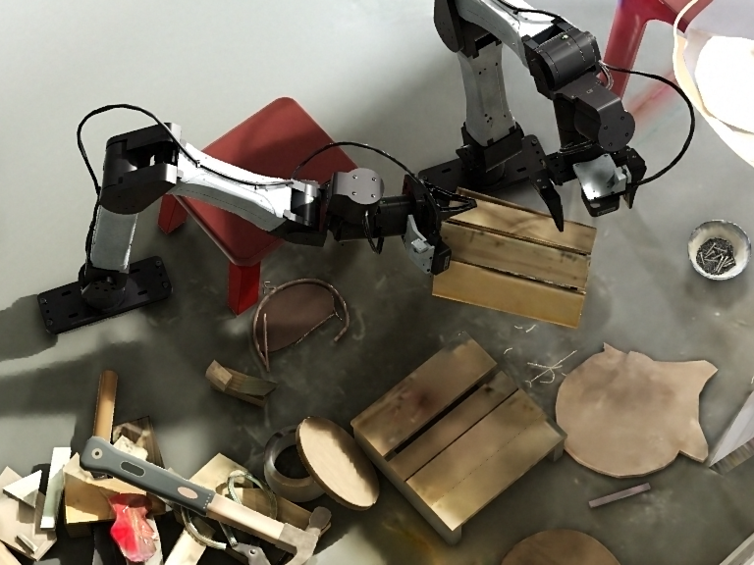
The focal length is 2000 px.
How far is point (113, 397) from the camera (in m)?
2.951
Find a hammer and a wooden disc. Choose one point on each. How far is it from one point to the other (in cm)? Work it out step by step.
Hammer: at (154, 481), depth ≈ 279.9 cm
Wooden disc: at (340, 464), depth ≈ 283.6 cm
Difference in the image plane ≈ 26.1 cm
Depth difference = 283.6 − 279.9 = 3.7 cm
Straight-line distance = √(difference in the image plane² + depth difference²) = √(26.1² + 3.7²) = 26.4 cm
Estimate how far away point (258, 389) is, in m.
2.939
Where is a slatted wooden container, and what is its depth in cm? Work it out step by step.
Position in the image: (498, 222)
Opposite edges: (501, 310), (525, 207)
Size in pixels = √((525 − 501)² + (310 − 207)²) = 106 px
Actual size ≈ 15.4 cm
Distance from the camera = focal length × actual size ÷ size in pixels = 2000 × 15.4 ÷ 106 = 290.6 cm
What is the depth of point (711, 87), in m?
2.544
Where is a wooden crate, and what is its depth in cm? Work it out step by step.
Position in the image: (501, 451)
Opposite edges: (396, 487), (518, 386)
Size in pixels = √((518 − 396)² + (487 − 386)²) = 158 px
Actual size ≈ 22.8 cm
Distance from the camera = focal length × actual size ÷ size in pixels = 2000 × 22.8 ÷ 158 = 288.6 cm
